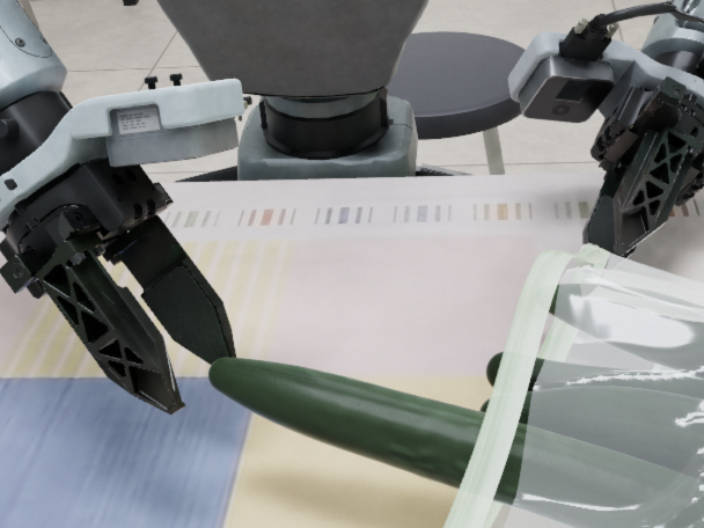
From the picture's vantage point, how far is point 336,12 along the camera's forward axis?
0.73 meters

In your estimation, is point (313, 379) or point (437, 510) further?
point (437, 510)

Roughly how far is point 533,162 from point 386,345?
1833 millimetres

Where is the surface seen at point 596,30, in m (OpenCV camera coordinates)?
(0.129, -0.123, 0.612)

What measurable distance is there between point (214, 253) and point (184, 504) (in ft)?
0.72

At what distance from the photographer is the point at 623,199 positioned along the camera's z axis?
59.8 cm

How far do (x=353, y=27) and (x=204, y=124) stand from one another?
312 millimetres

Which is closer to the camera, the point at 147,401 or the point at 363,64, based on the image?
the point at 147,401

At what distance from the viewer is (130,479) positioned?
21.16 inches

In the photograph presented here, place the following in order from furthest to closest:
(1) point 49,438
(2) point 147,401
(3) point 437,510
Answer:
1. (1) point 49,438
2. (3) point 437,510
3. (2) point 147,401

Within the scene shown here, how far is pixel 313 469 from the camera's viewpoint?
1.752 ft

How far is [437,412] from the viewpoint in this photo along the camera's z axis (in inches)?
17.99

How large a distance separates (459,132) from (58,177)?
112.0 centimetres

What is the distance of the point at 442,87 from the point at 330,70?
2.804 ft

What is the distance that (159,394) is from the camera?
464 mm

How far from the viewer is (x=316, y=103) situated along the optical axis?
2.672 ft

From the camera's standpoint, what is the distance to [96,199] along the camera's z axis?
0.46m

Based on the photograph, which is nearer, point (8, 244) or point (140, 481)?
point (8, 244)

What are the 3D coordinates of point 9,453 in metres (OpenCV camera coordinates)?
(-0.167, 0.092, 0.561)

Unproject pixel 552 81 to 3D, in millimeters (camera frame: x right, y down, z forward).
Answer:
(108, -99, 629)

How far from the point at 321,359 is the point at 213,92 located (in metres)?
0.20

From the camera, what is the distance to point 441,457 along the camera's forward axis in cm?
45.1

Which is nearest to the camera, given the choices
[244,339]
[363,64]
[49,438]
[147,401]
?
[147,401]
